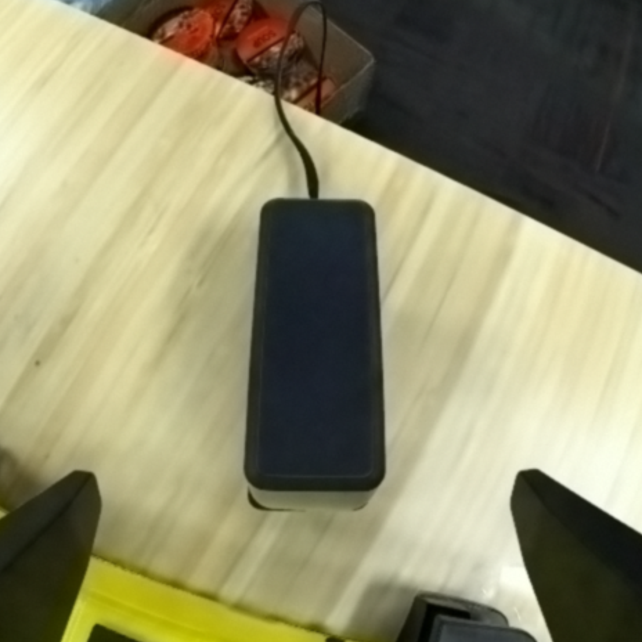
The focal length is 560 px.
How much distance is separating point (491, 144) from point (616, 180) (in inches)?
12.26

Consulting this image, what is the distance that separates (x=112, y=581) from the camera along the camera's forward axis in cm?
16.4

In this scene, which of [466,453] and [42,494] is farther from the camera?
[466,453]

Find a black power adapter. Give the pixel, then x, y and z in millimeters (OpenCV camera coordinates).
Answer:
[338,381], at (4, 13, 125)

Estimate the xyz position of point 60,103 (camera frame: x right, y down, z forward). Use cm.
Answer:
(-11.5, -9.0, 21.4)

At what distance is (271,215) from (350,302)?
3.1 cm

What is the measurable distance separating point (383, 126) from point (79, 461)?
1.085m

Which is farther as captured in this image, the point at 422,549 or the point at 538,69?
the point at 538,69

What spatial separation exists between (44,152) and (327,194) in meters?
0.120

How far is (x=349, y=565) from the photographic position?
0.612 feet

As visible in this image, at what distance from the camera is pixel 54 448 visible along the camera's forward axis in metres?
0.189

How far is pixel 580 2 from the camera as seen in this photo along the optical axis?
1.232m

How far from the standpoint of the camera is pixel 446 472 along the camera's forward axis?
194 millimetres

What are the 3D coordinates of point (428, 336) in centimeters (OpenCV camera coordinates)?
(3.8, 0.6, 20.2)

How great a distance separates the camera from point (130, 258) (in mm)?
203

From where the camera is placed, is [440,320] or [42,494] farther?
[440,320]

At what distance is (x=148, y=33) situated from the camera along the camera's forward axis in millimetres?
1015

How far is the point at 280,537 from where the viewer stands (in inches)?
7.38
